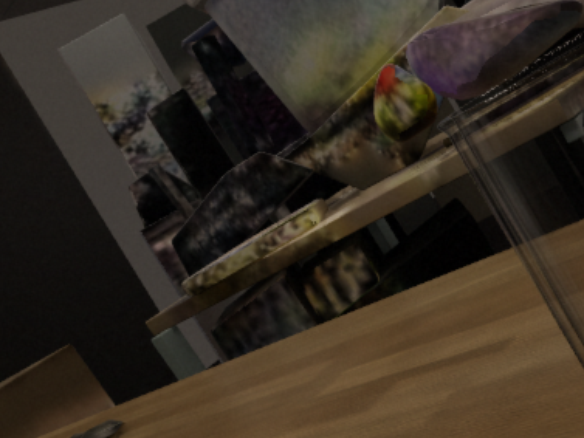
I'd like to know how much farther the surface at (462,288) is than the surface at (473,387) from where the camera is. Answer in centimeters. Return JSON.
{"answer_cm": 16.7}
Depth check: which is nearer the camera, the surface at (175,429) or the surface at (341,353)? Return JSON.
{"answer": "surface at (341,353)"}
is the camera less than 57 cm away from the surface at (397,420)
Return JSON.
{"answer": true}
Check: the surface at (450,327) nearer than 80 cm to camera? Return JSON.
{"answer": true}
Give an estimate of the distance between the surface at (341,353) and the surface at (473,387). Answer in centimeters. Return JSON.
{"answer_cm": 20.0}
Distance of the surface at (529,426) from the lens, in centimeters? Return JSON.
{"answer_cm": 24.2}
